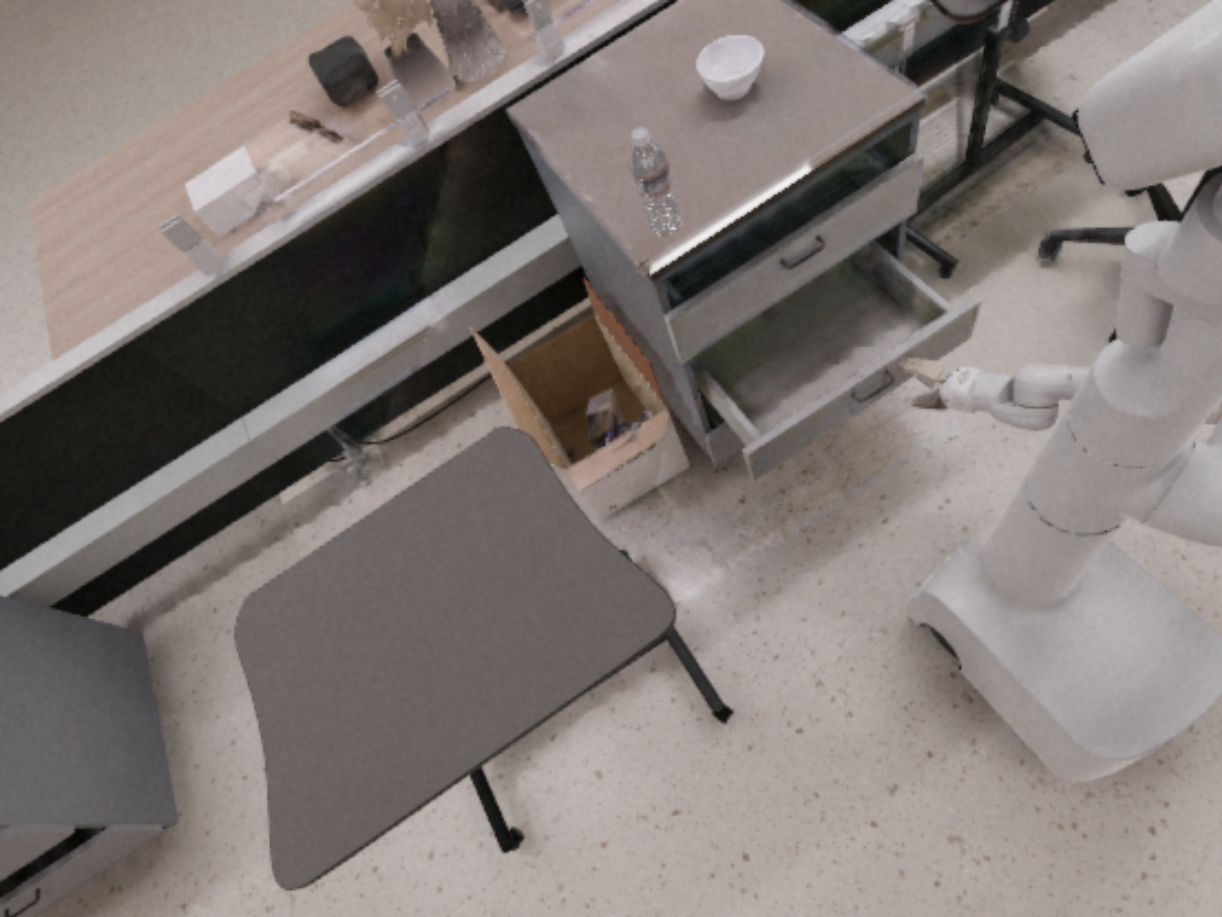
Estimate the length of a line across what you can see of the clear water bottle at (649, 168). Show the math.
Real size ≈ 19.3 cm
Opposite edges: (636, 128), (671, 233)
Apparent size = √((671 − 636)² + (233 − 128)²) = 111 px
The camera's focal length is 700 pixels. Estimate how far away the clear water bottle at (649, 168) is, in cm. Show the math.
Distance from the camera = focal length × real size / apparent size = 700 × 19.3 / 111 = 121.7 cm
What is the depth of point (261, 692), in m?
1.169
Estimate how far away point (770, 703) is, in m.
1.726
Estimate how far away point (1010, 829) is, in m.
1.503
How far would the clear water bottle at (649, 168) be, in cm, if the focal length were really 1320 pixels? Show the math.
Distance from the camera = focal length × real size / apparent size = 1320 × 19.3 / 111 = 229.5 cm
